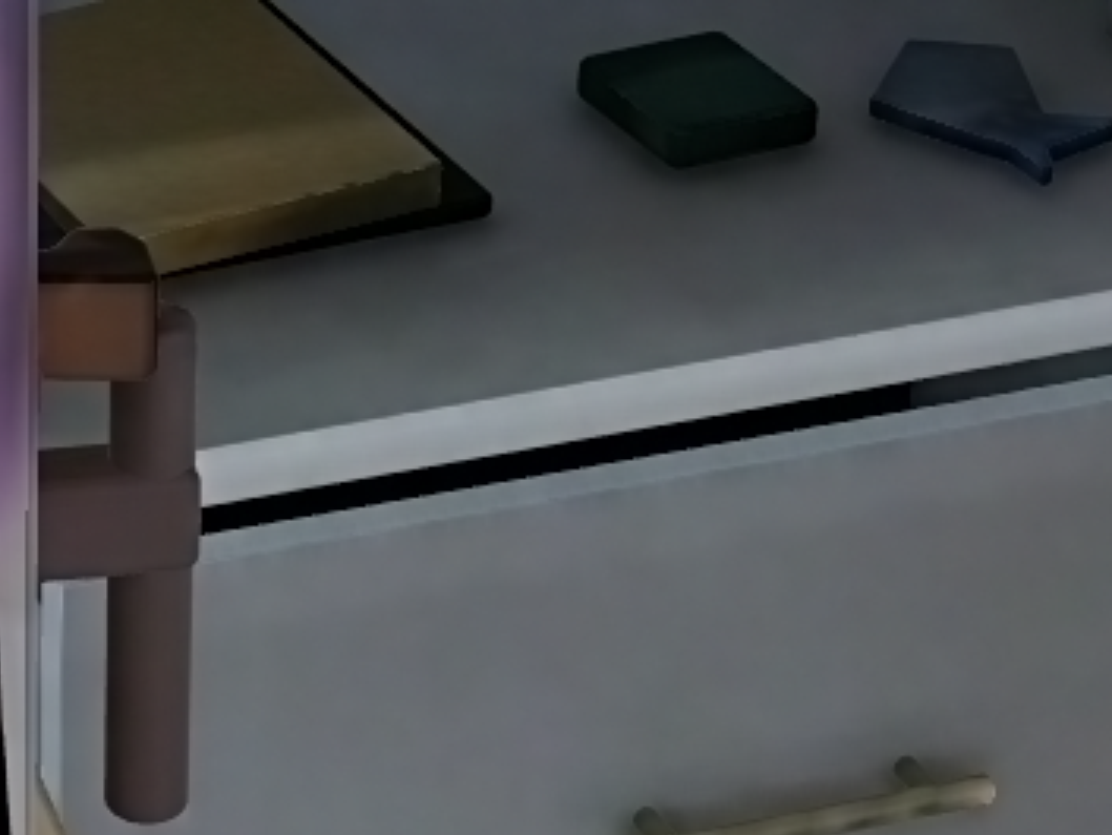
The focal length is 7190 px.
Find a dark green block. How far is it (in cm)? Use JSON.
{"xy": [656, 105], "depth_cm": 245.0}
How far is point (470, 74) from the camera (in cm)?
250.9
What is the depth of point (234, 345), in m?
2.326
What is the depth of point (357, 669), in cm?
229.6
